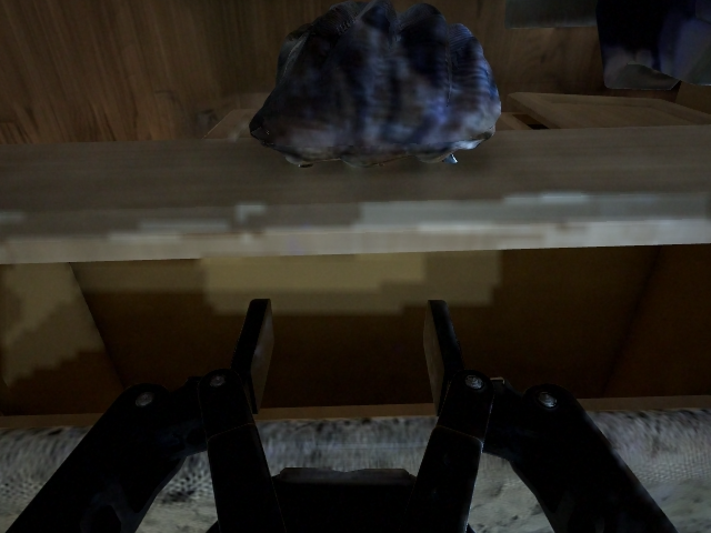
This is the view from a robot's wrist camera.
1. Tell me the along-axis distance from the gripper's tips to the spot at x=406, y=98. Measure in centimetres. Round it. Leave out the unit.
7
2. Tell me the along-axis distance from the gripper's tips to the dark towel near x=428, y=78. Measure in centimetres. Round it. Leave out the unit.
8
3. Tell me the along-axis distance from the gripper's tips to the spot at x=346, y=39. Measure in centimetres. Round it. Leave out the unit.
10
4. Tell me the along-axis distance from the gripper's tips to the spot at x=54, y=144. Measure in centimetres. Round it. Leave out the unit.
14
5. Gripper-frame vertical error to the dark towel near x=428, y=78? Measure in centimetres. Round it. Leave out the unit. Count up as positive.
7
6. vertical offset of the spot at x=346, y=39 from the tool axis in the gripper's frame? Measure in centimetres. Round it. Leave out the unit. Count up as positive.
9
